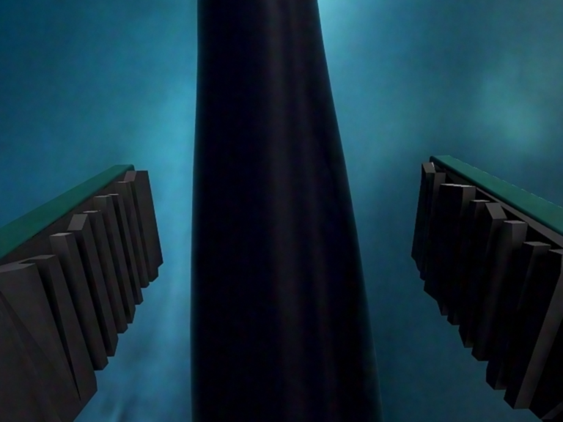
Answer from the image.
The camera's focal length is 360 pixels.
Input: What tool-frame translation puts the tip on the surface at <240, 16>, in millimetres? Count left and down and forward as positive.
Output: [10, -42, 18]
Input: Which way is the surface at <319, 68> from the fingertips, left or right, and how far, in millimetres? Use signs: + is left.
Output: -9
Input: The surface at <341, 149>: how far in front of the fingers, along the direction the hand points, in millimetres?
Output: 7
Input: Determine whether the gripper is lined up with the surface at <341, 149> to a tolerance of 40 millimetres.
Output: yes
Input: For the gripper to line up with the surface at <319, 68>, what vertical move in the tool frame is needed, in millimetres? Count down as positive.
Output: -30
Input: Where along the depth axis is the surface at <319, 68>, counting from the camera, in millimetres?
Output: 85
